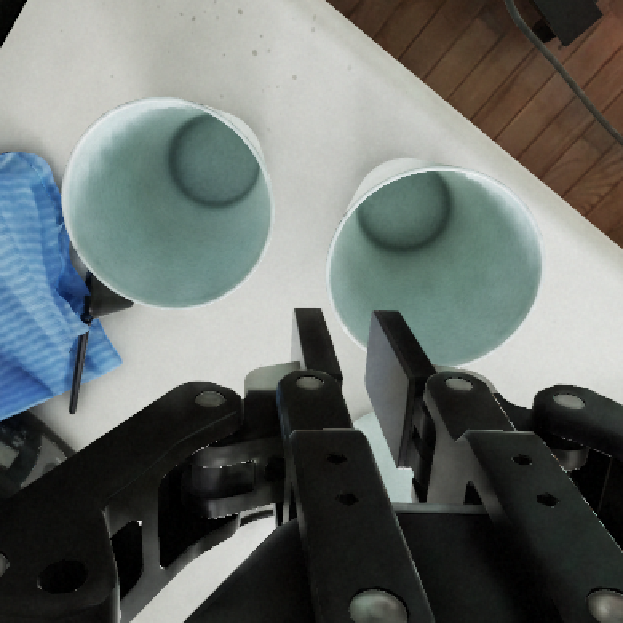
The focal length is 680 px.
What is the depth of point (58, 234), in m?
0.42
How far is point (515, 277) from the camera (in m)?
0.30
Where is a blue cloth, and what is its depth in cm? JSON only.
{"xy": [0, 293], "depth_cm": 43.5}
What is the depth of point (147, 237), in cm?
34.3
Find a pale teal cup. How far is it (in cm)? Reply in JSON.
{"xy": [128, 216], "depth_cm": 33.9}
